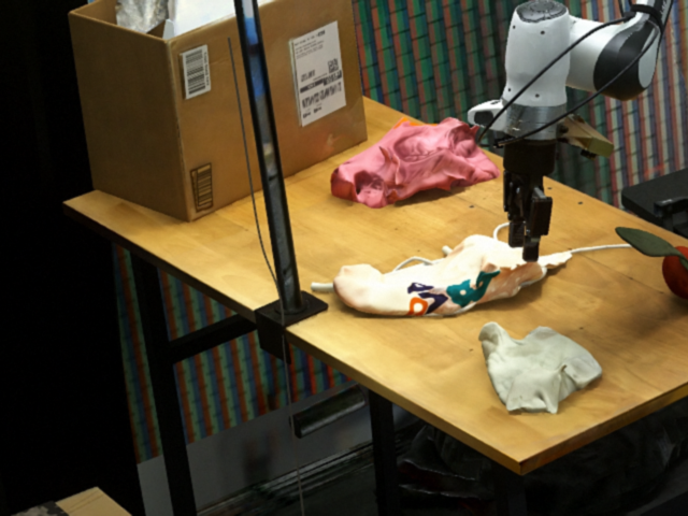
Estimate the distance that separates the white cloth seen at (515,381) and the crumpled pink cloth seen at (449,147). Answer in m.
0.73 m

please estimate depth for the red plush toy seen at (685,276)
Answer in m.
3.90 m

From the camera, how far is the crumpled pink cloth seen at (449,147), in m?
4.35 m

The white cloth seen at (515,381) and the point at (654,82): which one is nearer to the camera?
the white cloth seen at (515,381)

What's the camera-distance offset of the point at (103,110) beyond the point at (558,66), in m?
0.74 m

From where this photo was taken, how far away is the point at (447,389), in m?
3.78 m

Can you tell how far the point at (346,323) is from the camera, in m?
3.99 m

